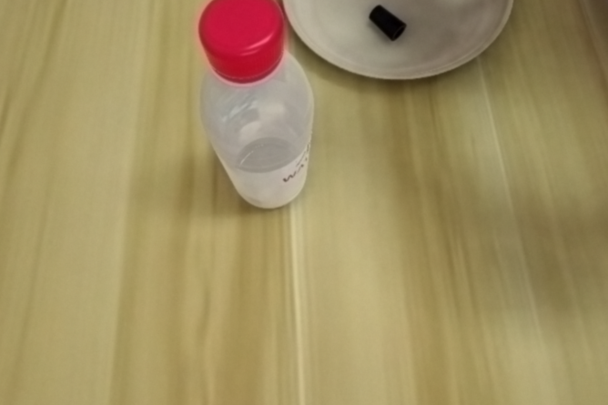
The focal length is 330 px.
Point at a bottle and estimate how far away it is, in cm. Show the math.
Pixel: (260, 169)
Endpoints: (209, 141), (313, 118)
Apparent size = √((313 − 209)² + (141 − 118)²) = 107 px
Actual size ≈ 5.3 cm
Distance = focal length × actual size / apparent size = 330 × 5.3 / 107 = 16.3 cm
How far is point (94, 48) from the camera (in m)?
0.33
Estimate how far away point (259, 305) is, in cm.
25.1
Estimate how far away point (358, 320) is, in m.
0.24
